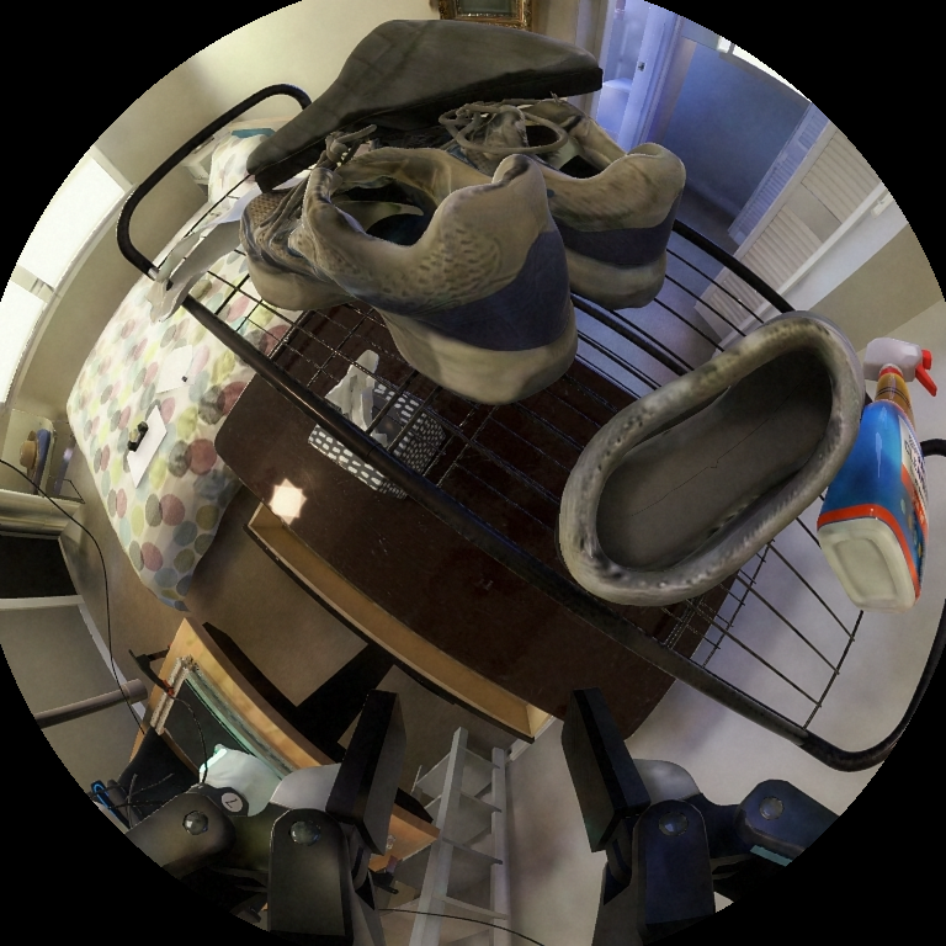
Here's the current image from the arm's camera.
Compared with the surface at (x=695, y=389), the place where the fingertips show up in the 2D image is lower.
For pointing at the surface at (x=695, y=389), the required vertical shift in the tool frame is up.
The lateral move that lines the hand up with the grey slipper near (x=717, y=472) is 12.8 cm right.
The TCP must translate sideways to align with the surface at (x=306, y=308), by 11.2 cm left.
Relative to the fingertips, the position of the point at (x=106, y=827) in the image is lower.
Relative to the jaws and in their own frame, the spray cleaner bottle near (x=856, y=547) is 23.3 cm right, 1.2 cm up and 4.1 cm forward.
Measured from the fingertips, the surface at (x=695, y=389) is 14.4 cm away.
